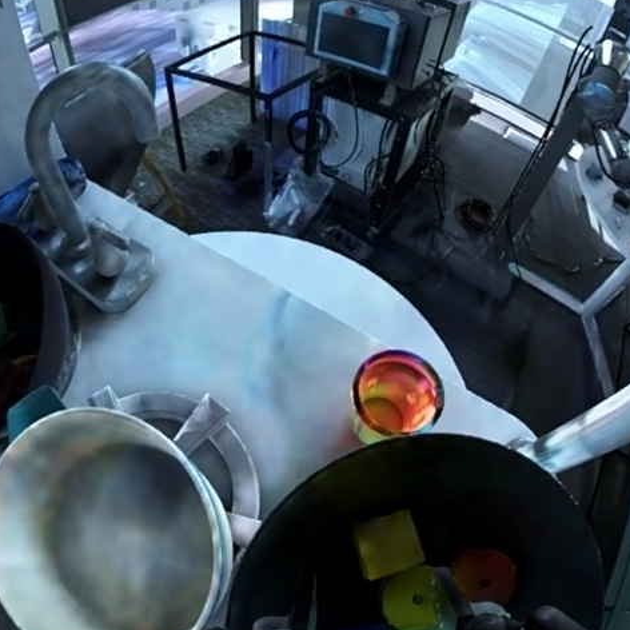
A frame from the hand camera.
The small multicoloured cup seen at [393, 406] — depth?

roughly 0.262 m

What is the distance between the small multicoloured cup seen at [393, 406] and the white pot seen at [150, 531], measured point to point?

roughly 0.173 m

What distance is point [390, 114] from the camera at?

roughly 1.307 m

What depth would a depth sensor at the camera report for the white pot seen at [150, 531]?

roughly 0.186 m

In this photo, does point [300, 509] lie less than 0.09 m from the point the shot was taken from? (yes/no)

no

